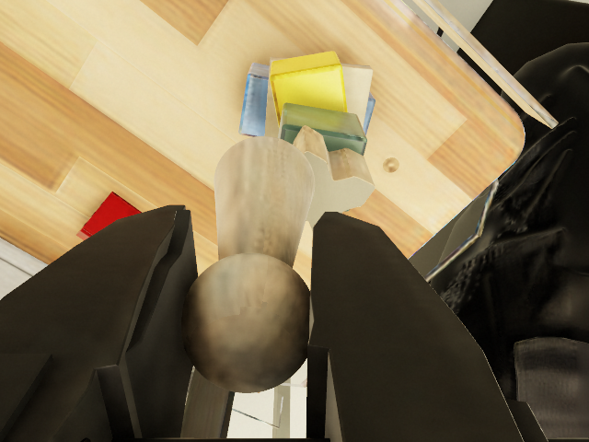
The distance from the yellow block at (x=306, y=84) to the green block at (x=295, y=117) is 21 mm.
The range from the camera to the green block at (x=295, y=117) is 172 mm.
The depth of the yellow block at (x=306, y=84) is 185 mm.
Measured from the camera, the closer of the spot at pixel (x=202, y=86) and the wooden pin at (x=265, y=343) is the wooden pin at (x=265, y=343).
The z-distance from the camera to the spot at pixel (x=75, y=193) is 281 mm.
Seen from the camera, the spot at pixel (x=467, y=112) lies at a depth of 259 mm.
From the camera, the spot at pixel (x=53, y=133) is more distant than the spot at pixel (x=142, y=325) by 212 mm.
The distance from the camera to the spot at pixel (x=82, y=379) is 43 mm.
